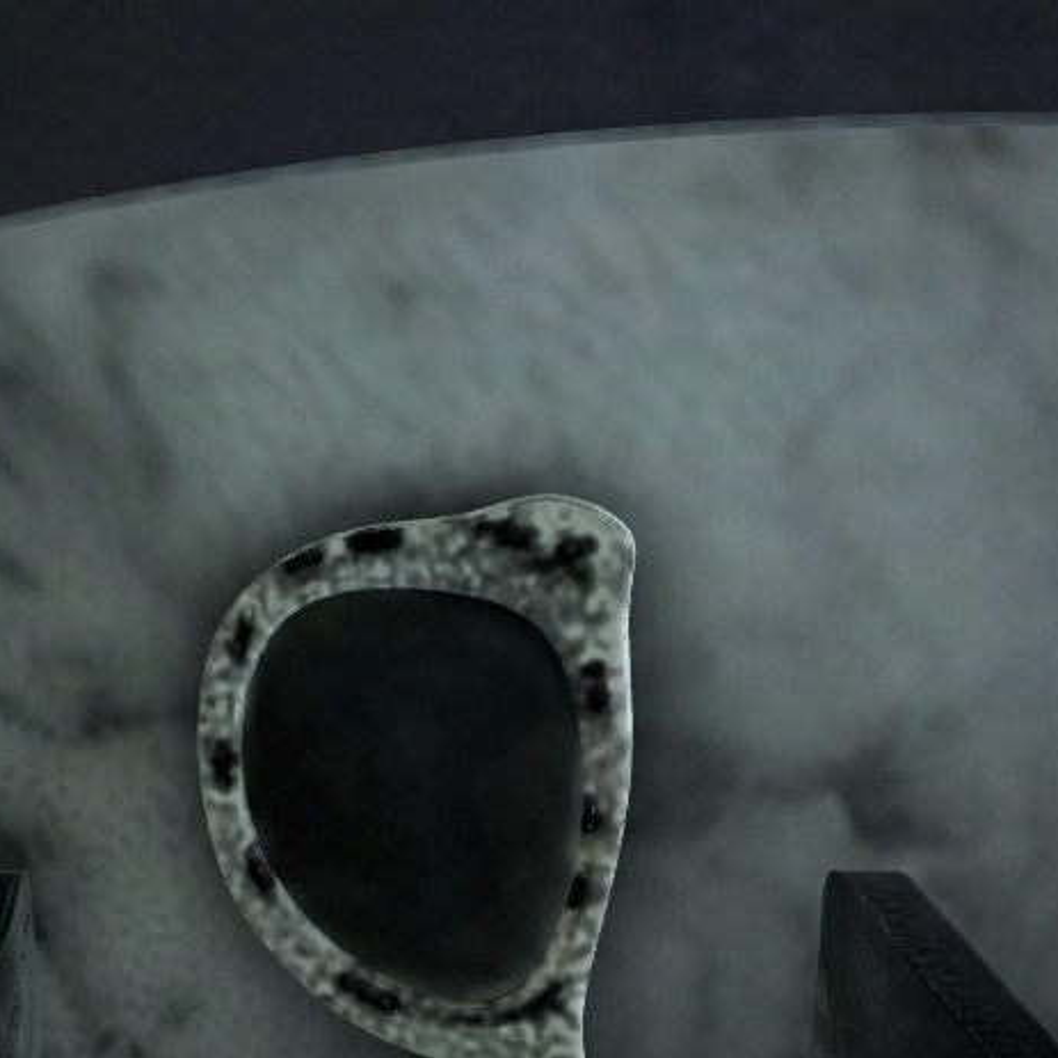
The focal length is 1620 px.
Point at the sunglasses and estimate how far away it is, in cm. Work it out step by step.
Position in the image: (391, 848)
Endpoints: (410, 1051), (417, 521)
Size in pixels = √((417 - 410)² + (1051 - 521)²) = 530 px
Physical size ≈ 5.3 cm
Depth = focal length × physical size / size in pixels = 1620 × 5.3 / 530 = 16.2 cm
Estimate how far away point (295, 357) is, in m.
0.168
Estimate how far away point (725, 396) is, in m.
0.169
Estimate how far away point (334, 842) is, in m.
0.164
